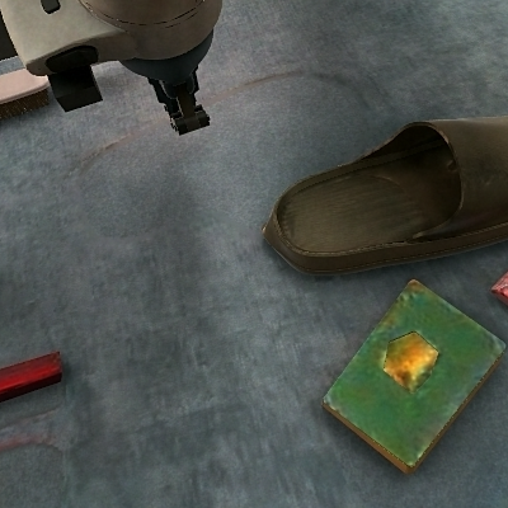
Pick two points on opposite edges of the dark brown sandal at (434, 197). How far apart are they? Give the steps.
Physical span ≈ 11.3 cm
Opposite edges: (419, 122), (446, 256)
Span in pixels = sqrt((446 - 419)^2 + (256 - 122)^2) = 137 px
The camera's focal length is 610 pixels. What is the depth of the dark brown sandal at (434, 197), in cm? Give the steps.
Depth = focal length * physical span / span in pixels = 610 * 11.3 / 137 = 50.3 cm
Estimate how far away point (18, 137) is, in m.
0.662
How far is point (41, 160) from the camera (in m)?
0.640
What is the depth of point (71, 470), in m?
0.468
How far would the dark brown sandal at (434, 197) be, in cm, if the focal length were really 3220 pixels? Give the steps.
Depth = focal length * physical span / span in pixels = 3220 * 11.3 / 137 = 265.6 cm
